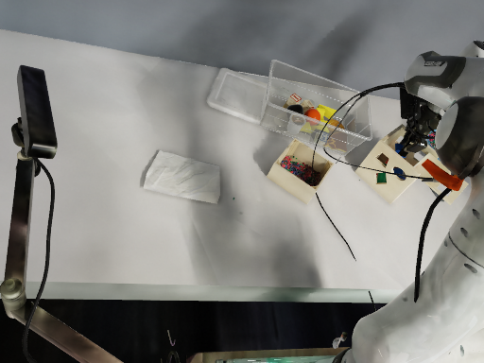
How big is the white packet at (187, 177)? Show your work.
True span ≈ 18.0 cm
Opposite edges: (149, 168), (220, 185)
Span in the image = √((220 - 149)² + (185 - 168)²) = 73 px
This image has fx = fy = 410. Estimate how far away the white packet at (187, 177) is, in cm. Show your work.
Depth = focal length × true span / span in the image = 410 × 18.0 / 73 = 101.1 cm
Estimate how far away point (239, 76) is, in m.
1.34
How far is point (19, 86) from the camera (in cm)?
59.5
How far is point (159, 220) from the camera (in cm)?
94.7
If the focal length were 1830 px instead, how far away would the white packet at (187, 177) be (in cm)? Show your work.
Depth = focal length × true span / span in the image = 1830 × 18.0 / 73 = 451.2 cm
